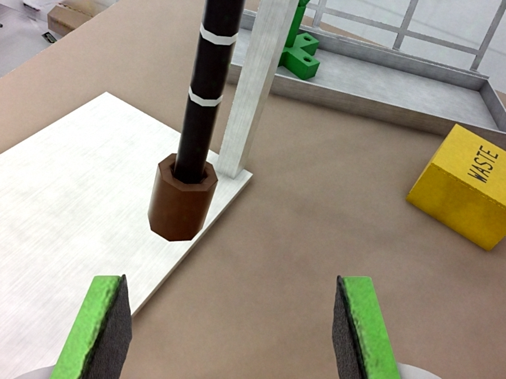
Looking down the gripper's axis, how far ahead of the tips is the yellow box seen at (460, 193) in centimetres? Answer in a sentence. Only counting the approach direction, the yellow box seen at (460, 193) is forward of the fingertip plane by 27.5 cm.
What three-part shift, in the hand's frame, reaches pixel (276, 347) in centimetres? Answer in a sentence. Along the gripper's own axes, pixel (276, 347) is offset from the fingertips by 2.3 cm to the right, 16.5 cm down and 12.7 cm forward.
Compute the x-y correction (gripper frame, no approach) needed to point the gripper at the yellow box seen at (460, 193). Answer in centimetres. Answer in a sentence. In the gripper frame, pointing the fingers straight at the yellow box seen at (460, 193) calls for a shift of 20.1 cm to the right and 12.7 cm down.
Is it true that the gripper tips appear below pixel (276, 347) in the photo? No.
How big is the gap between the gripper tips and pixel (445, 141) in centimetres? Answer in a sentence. The separation between the fingertips and pixel (445, 141) measures 39.6 cm.
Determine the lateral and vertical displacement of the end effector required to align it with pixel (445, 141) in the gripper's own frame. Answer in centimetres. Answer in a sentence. The sideways and vertical offset from the gripper's axis to pixel (445, 141) is 20.0 cm to the right and 9.7 cm down.
